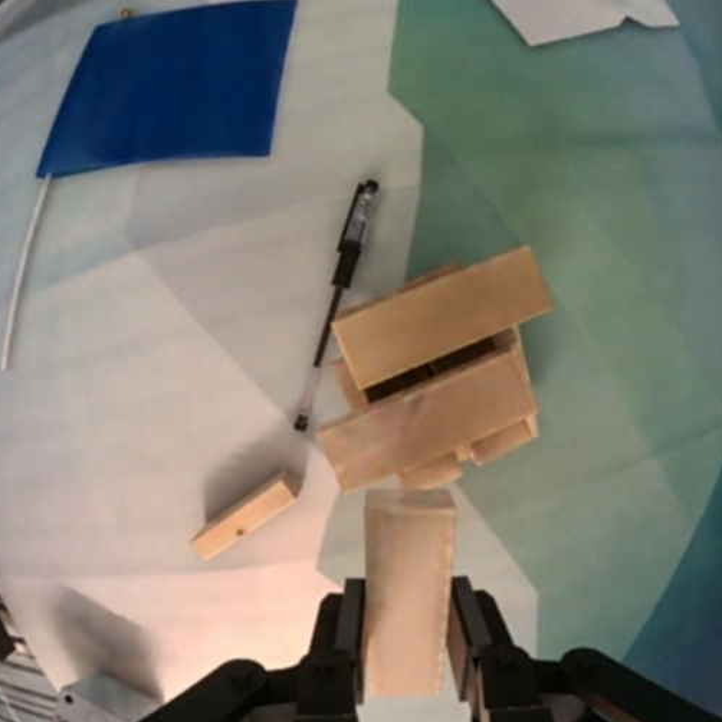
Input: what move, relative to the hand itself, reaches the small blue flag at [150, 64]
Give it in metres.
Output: left: 0.177, up: 0.286, forward: 0.135
